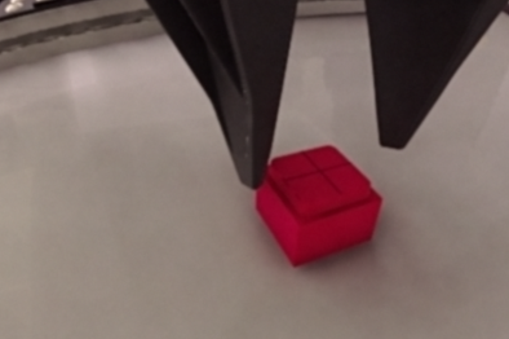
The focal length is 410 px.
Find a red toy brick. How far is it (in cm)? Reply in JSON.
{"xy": [323, 202], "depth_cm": 12.0}
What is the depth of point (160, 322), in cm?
11.4
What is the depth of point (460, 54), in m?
0.10
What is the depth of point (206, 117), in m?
0.21
